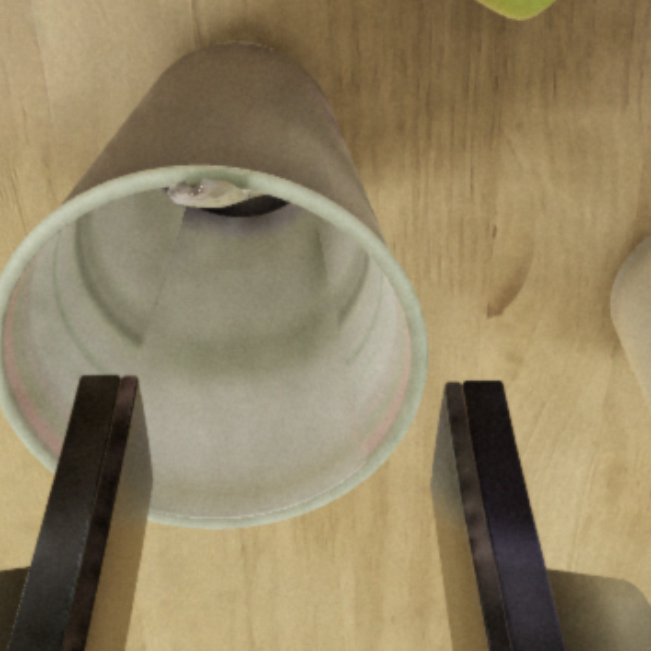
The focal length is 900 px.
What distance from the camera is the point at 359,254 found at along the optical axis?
9.62 inches

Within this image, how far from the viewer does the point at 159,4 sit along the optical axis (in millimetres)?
277

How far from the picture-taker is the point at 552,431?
382 mm

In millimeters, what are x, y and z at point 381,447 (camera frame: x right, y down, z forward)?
(12, 27, 203)

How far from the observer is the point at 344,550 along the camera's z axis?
41.7cm

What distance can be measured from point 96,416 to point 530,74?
0.764ft

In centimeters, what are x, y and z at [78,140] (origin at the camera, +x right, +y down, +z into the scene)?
(-8.5, -6.3, 30.2)

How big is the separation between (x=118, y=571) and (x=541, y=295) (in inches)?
10.56

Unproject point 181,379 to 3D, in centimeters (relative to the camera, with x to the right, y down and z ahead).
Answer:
(-3.9, 1.4, 24.6)

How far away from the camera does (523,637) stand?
0.09m

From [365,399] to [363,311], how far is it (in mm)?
27

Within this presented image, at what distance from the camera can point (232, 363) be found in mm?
254

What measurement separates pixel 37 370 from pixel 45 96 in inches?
4.98

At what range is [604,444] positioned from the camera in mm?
387

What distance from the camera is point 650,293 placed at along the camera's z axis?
310 millimetres

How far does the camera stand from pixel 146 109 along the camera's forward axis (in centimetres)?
22.5
